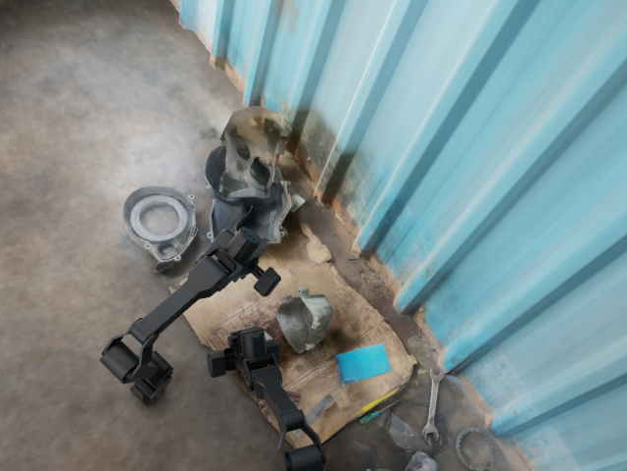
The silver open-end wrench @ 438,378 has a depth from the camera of 1.78 meters.
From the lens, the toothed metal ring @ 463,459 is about 1.68 meters away.
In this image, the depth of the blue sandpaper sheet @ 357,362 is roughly 1.74 meters.
